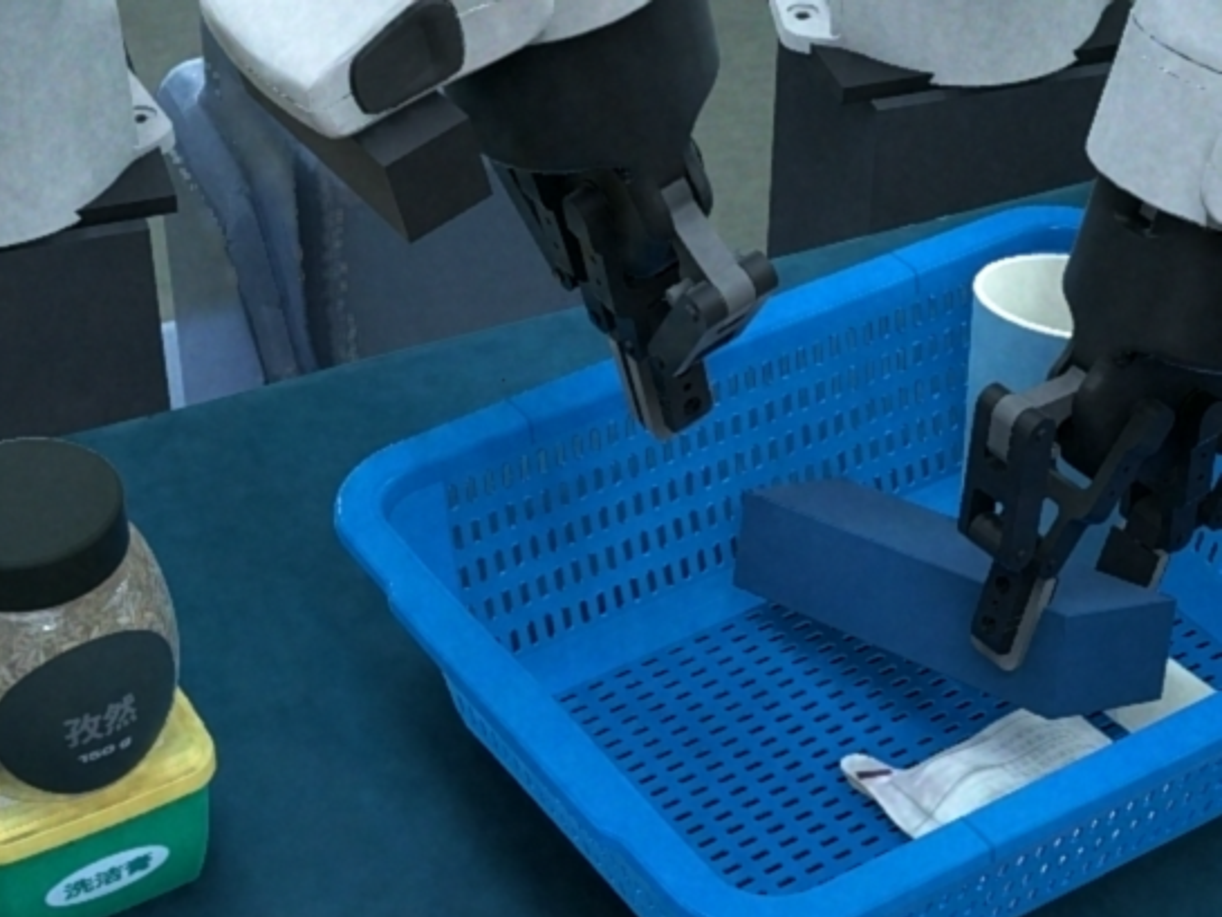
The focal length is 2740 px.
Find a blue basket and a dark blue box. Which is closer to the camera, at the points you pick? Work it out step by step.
Blue basket: at (599, 812), depth ~ 82.5 cm
Dark blue box: at (799, 554), depth ~ 100.3 cm
Comparison: 82.5 < 100.3
Closer to the camera: blue basket
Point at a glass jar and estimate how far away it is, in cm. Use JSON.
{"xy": [23, 711], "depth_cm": 83.5}
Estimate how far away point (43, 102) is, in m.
1.237
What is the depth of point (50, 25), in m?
1.226
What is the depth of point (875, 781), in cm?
96.1
